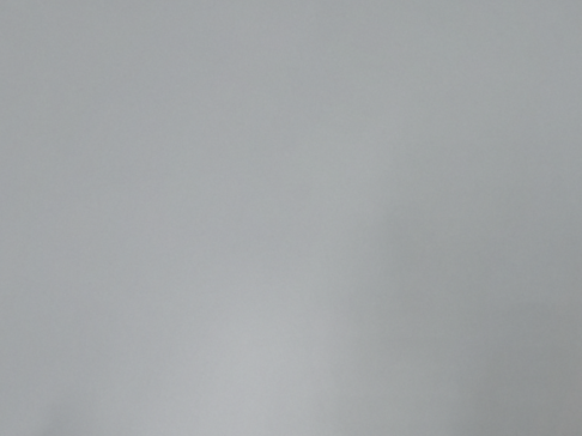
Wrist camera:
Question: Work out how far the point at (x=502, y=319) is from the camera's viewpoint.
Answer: 17.7cm

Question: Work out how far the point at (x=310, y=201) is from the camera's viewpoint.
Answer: 18.4cm

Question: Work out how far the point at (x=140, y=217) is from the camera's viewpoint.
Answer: 18.2cm

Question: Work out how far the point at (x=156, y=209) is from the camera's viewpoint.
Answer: 18.3cm

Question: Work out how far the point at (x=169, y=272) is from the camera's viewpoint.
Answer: 17.9cm

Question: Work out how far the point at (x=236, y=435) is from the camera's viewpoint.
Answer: 16.9cm

